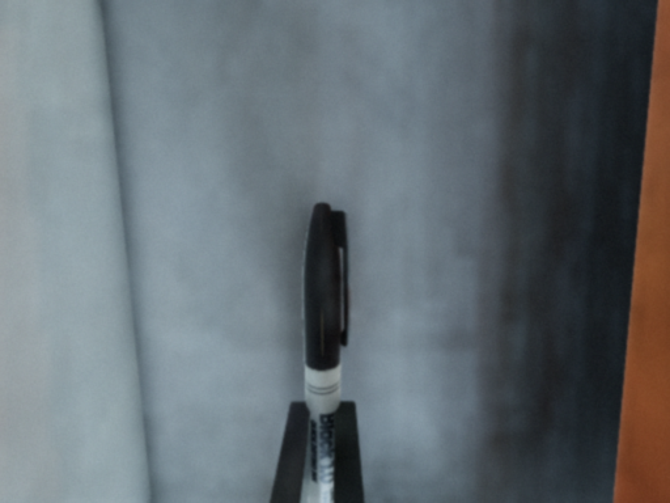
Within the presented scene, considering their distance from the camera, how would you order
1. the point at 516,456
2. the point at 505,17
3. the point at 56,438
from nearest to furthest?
1. the point at 56,438
2. the point at 505,17
3. the point at 516,456

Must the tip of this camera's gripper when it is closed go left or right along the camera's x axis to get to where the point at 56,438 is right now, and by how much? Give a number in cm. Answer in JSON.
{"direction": "left", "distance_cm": 8.1}

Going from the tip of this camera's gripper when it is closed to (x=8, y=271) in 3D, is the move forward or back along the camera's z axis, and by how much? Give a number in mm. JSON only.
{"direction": "back", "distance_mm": 21}

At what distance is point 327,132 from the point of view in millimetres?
102

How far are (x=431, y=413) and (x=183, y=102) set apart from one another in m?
0.184

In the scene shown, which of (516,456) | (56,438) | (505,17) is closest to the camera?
(56,438)

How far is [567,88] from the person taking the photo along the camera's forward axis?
11.0cm

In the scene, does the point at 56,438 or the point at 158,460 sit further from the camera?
the point at 158,460

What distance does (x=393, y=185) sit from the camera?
10.6 cm

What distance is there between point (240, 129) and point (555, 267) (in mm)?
166

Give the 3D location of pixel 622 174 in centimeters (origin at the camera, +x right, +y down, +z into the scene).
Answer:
(14.5, -3.9, 11.6)

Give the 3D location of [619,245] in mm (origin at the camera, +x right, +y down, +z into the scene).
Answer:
(148, -3, 119)

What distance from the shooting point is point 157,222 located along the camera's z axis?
9.9cm

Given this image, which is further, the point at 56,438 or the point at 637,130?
the point at 637,130

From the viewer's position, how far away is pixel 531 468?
126 mm

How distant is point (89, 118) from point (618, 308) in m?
0.256

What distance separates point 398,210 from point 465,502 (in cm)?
16.1

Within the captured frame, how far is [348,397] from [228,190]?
112 mm

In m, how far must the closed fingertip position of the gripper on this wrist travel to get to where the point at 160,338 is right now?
0.080

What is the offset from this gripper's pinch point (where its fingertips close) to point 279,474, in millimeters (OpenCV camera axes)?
(-10, -5, -24)

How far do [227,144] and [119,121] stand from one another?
4.3 cm

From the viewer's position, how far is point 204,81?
9.6 cm

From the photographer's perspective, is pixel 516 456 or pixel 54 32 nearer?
pixel 54 32

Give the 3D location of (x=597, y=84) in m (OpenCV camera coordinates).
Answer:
(0.127, -0.080, 0.111)

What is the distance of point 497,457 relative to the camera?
4.87 inches

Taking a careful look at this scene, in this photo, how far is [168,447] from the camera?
107 millimetres

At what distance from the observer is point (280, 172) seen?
0.333 feet
